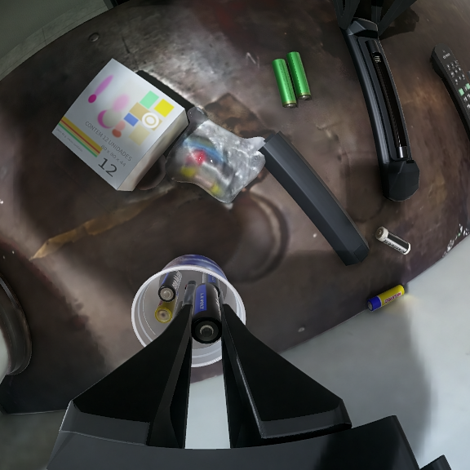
to get to the white printed box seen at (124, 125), which way does the gripper go and how far on each axis
Use a full sentence.
The hand-frame displacement from the fingertips to the white printed box is 6.3 cm to the left, 8.3 cm up and 11.0 cm forward.

Sideways, where's the black battery cover seen at (308, 186) compared to the fingertips? Use a full sentence.
Measured left/right from the fingertips, the black battery cover seen at (308, 186) sits 9.1 cm to the right.

How far is the black battery cover seen at (308, 186) in front of your fingers, counting only the direction they point? Use a full sentence.
Projected onto the approach axis, the distance from the fingertips to the black battery cover seen at (308, 186) comes to 12.6 cm.

